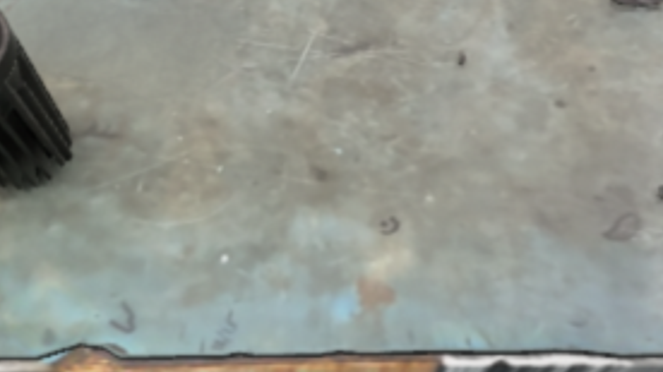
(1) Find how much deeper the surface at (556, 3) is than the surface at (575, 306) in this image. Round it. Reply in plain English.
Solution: The surface at (556, 3) is farther by 7 centimeters.
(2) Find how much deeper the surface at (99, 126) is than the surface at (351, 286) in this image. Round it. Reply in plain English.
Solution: The surface at (99, 126) is farther by 4 centimeters.
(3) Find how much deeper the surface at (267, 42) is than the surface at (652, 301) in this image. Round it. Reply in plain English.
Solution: The surface at (267, 42) is farther by 7 centimeters.
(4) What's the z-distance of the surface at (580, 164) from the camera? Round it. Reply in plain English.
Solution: The camera is 31 centimeters from the surface at (580, 164).
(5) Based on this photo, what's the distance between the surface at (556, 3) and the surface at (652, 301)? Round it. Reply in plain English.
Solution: Best guess: 15 centimeters.
